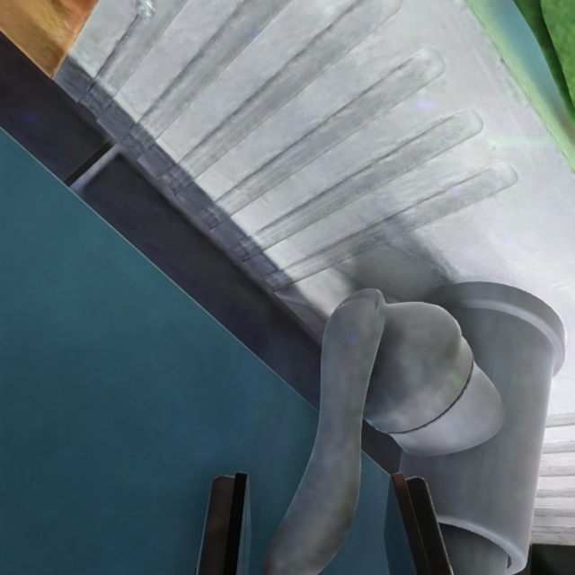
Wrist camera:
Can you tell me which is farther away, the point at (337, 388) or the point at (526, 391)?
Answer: The point at (526, 391)
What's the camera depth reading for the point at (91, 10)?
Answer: 5.8 in
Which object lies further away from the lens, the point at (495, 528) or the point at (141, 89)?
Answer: The point at (141, 89)
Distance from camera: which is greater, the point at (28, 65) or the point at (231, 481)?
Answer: The point at (28, 65)
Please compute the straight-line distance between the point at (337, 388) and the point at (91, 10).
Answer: 5.0 in
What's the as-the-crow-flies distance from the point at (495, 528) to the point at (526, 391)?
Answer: 1.6 in
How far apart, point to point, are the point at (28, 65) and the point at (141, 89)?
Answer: 1.6 in
